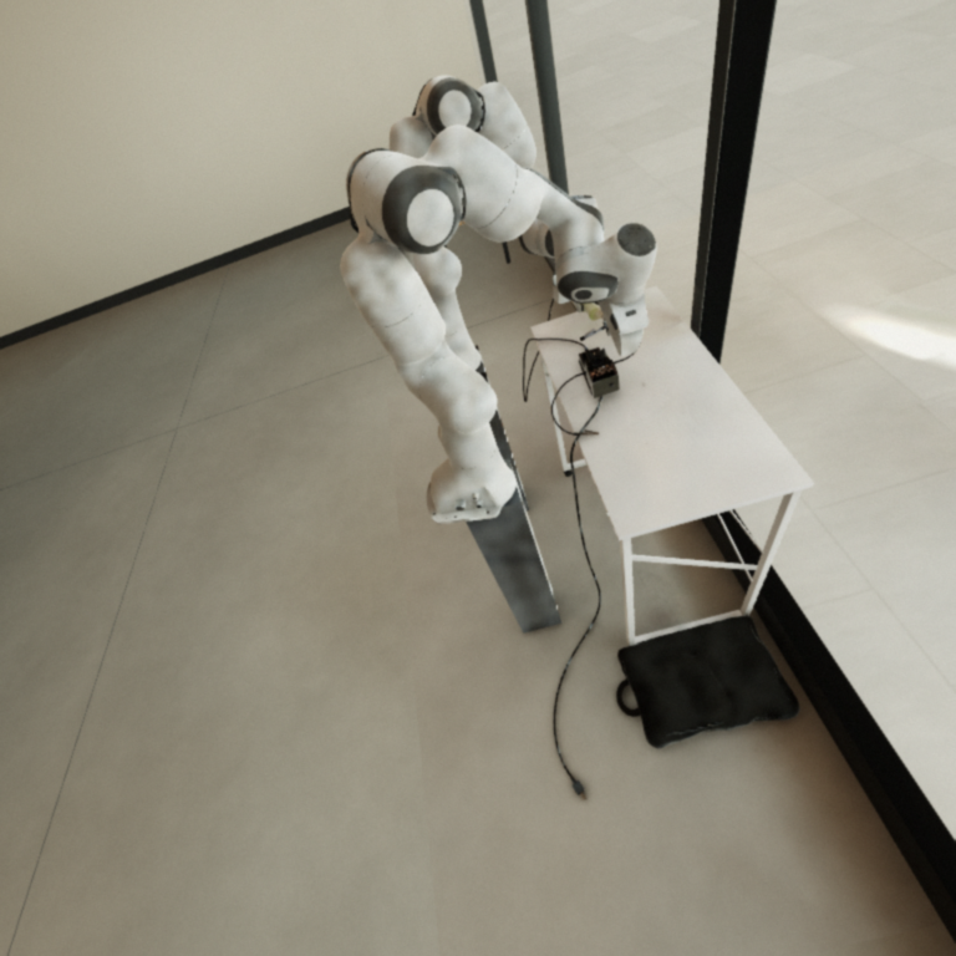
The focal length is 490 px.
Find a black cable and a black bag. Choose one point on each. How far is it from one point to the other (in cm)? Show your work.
Black cable: pixel (575, 786), depth ≈ 139.7 cm
Black bag: pixel (681, 707), depth ≈ 137.7 cm
Gap in the image plane ≈ 37.5 cm
Depth gap = 139.7 − 137.7 = 2.0 cm
Straight-line distance = √(gap in the image plane² + depth gap²) = √(37.5² + 2.0²) = 37.6 cm
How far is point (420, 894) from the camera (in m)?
1.35
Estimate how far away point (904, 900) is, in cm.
111.8
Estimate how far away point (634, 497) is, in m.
1.07
